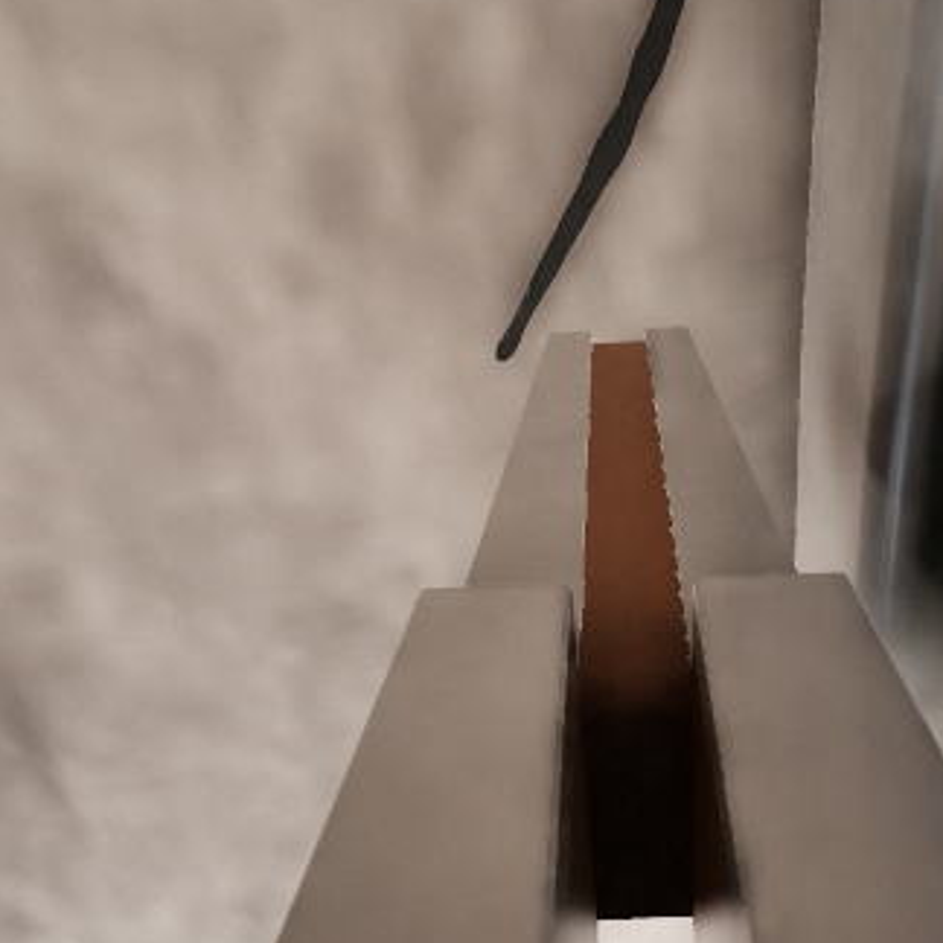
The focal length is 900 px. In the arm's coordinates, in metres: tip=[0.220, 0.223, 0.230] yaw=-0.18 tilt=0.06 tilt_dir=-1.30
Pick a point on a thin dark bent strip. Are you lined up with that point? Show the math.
Thin dark bent strip: pixel (650, 74)
Going straight down, the gripper lands at: (587, 101)
Offset right in the picture: about 0.018 m
Offset up in the picture: about 0.007 m
Picture right, in the arm's axes = (cos(yaw), sin(yaw)) = (cos(-0.18), sin(-0.18)) = (0.984, -0.179)
Picture up, in the arm's axes = (-sin(yaw), cos(yaw)) = (0.179, 0.984)
Move = offset right * picture right + offset up * picture up = 0.018 * (0.984, -0.179) + 0.007 * (0.179, 0.984) = (0.019, 0.004) m
New position = tip + move = (0.220, 0.223) + (0.019, 0.004) = (0.239, 0.227) m
Length of the move = sqrt(0.019^2 + 0.004^2) = 0.019 m
Lined up (within 0.02 m)? 0.019 < 0.02, so yes
